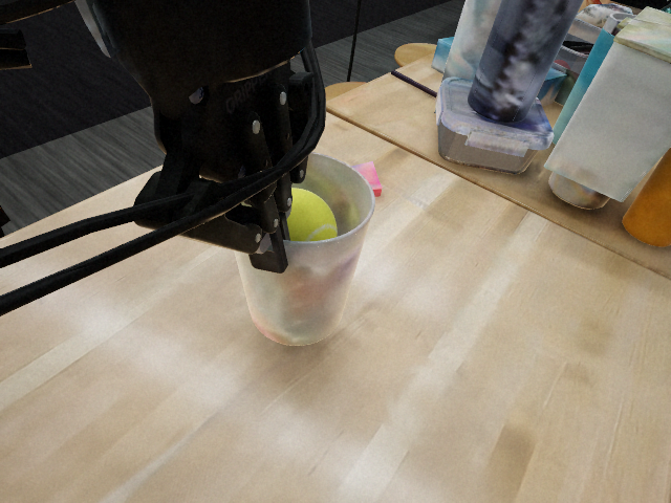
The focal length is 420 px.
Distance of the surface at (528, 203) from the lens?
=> 57.7 cm
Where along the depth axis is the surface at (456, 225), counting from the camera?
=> 52.2 cm
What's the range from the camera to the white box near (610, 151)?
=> 47.8 cm
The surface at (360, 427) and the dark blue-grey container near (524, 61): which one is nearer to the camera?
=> the surface at (360, 427)
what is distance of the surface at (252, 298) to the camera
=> 30.4 cm
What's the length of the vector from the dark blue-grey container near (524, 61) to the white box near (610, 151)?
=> 15.3 cm
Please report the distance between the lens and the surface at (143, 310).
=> 37.9 cm
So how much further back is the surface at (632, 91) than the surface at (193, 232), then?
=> 28.2 cm
